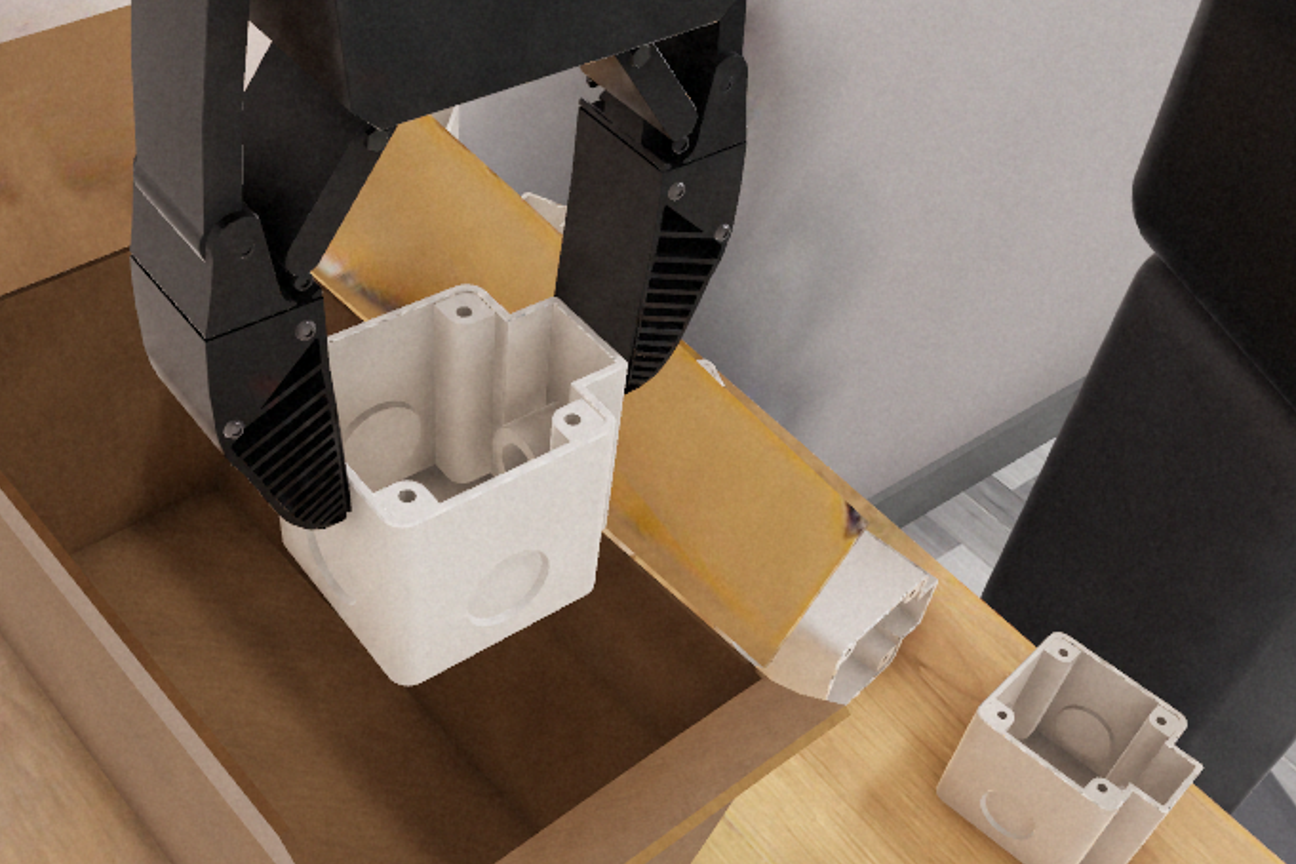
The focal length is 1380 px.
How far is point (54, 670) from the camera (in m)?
0.469
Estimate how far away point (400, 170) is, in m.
0.467
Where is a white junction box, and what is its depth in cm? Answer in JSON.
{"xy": [463, 440], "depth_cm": 33.0}
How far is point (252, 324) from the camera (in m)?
0.227
